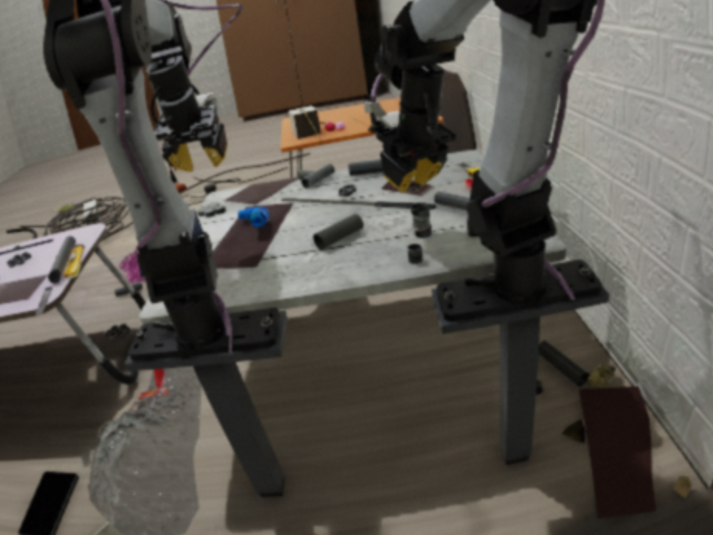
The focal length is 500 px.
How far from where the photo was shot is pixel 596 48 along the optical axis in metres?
0.735

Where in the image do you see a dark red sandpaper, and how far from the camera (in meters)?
[613, 483], 0.659 meters

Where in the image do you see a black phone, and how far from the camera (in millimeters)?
(37, 528), 712 millimeters

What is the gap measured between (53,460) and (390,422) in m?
0.703

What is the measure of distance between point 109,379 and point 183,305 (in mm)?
692

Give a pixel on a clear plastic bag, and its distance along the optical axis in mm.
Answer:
(141, 461), 770 mm

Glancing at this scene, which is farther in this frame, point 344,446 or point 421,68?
point 344,446

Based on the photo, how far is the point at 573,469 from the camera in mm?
705

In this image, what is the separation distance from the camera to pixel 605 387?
829mm

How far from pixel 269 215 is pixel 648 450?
80.5 cm

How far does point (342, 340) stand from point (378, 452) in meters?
0.329

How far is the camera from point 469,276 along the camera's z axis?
70.1 centimetres

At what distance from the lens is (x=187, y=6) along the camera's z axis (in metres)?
0.612

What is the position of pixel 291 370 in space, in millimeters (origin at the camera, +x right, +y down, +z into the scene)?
(-138, 217, 1044)

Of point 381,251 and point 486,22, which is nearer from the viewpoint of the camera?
point 381,251

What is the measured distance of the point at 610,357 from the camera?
2.933 feet

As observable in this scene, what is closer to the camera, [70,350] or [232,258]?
[232,258]

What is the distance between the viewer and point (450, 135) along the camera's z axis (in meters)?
0.716

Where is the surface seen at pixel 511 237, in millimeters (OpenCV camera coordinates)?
(175, -33, 552)

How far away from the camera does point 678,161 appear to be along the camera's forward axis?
59.0 cm
